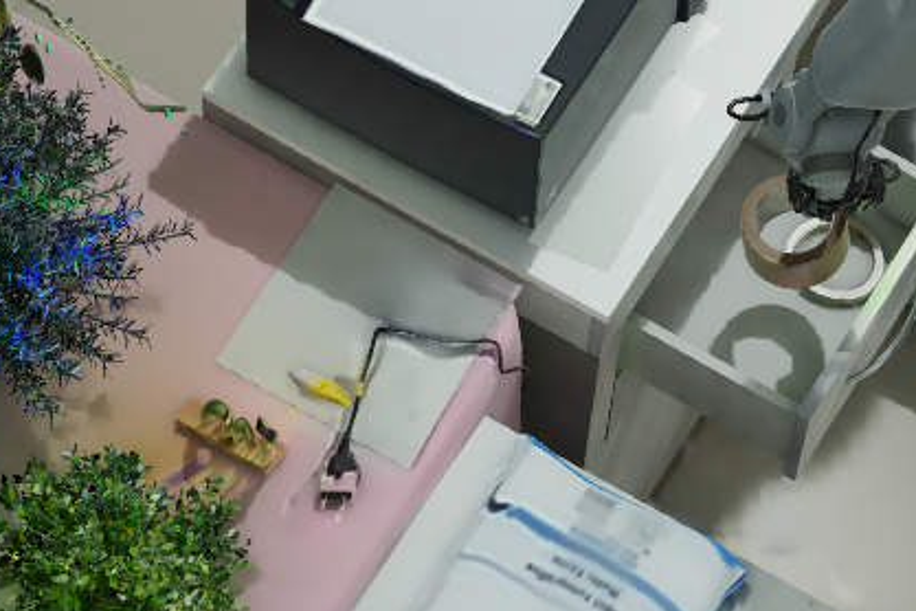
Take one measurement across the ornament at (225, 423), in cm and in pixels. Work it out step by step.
True size ≈ 10.1 cm
Endpoints: (187, 402), (280, 455)
Apparent size = √((280 - 187)² + (455 - 402)²) = 107 px
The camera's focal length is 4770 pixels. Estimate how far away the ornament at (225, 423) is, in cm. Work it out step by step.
Depth = focal length · true size / apparent size = 4770 · 10.1 / 107 = 450.3 cm
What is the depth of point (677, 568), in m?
4.379
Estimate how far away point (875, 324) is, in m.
4.625
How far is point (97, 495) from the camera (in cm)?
430.3
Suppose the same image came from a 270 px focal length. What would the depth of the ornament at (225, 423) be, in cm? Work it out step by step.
Depth = focal length · true size / apparent size = 270 · 10.1 / 107 = 25.5 cm
